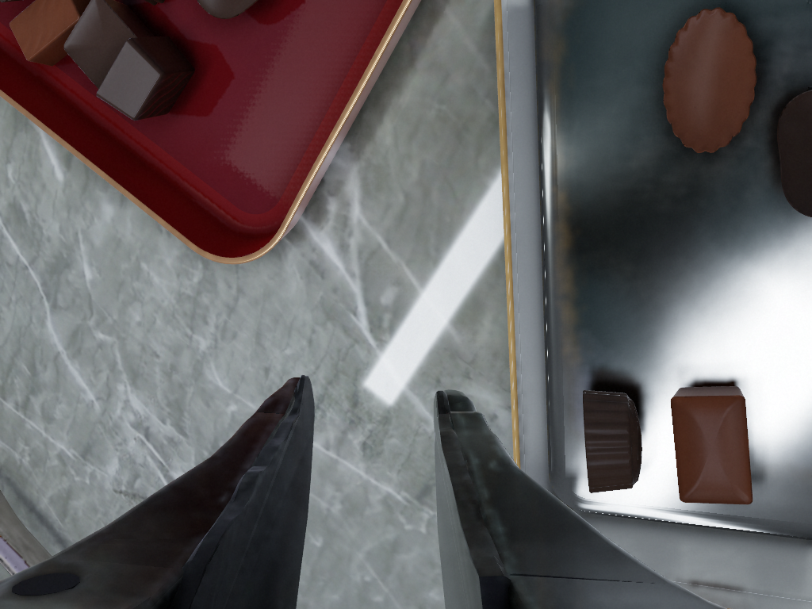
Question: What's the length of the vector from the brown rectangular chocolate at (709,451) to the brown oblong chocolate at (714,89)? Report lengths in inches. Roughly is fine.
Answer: 4 inches

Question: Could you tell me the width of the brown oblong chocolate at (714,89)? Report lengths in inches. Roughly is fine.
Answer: 1 inch

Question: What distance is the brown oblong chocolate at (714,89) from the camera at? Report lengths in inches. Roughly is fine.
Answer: 9 inches

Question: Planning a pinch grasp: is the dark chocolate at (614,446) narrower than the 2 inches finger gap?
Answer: yes

